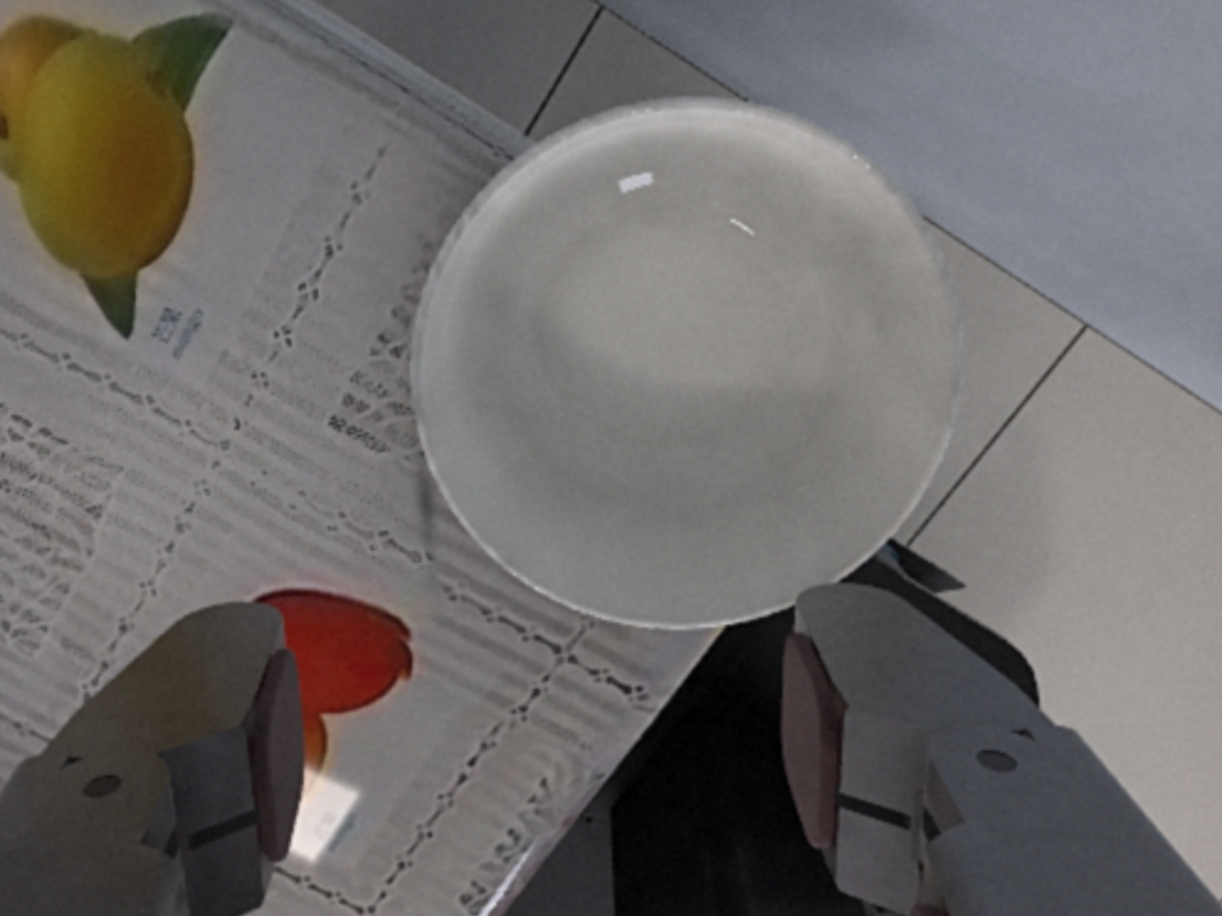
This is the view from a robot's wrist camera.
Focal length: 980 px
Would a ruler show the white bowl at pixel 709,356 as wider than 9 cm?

Yes

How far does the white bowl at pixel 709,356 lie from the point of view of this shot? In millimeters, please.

Approximately 280 mm

